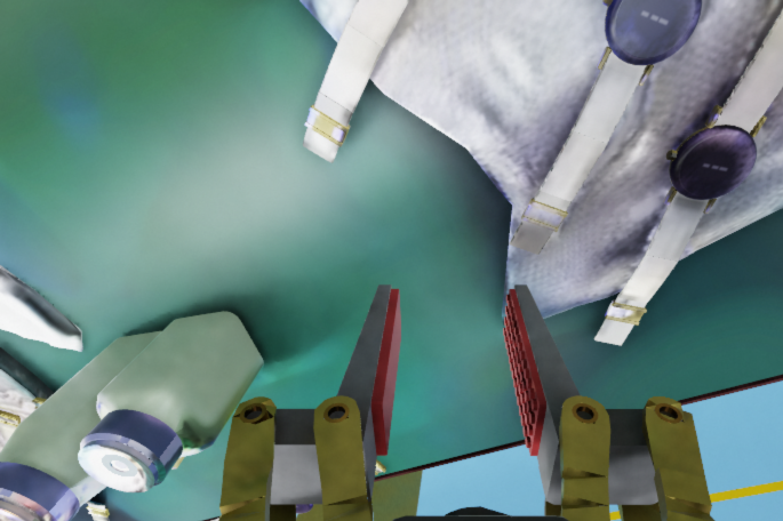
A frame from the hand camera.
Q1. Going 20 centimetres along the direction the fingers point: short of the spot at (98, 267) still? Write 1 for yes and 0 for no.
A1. 0

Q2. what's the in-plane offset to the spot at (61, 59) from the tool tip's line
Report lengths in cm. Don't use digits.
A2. twenty centimetres to the left, eight centimetres up

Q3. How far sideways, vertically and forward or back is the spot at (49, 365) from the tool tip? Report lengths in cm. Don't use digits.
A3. thirty-two centimetres to the left, fifteen centimetres down, thirteen centimetres forward

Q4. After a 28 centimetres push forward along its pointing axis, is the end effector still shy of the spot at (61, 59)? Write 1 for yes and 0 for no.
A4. 0

